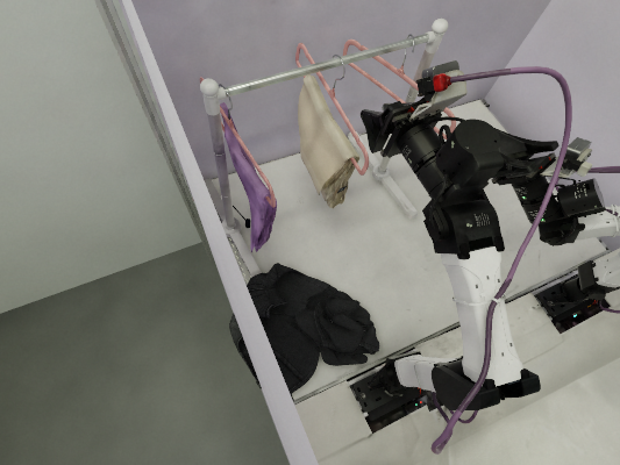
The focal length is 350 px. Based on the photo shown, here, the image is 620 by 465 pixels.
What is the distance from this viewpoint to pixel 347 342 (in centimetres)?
90.6

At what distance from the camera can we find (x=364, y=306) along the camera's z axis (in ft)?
3.228

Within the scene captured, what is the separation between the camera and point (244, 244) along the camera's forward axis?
1.010 metres

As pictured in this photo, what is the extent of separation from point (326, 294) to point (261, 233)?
0.971 ft

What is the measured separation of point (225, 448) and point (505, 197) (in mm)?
1469

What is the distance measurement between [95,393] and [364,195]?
1.420 meters

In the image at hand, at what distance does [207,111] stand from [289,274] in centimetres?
52.5

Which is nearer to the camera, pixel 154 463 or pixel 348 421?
pixel 348 421

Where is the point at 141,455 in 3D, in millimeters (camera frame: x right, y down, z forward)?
(-690, 912, 1400)

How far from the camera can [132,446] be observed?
1409mm

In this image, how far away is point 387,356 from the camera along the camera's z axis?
0.940m

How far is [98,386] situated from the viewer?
149.4 cm

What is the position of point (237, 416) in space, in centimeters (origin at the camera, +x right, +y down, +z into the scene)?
(-31.3, 80.1, 149.4)

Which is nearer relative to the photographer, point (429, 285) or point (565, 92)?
point (565, 92)

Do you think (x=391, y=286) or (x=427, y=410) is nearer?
(x=427, y=410)

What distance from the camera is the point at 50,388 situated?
147.3cm

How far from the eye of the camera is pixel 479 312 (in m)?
0.457
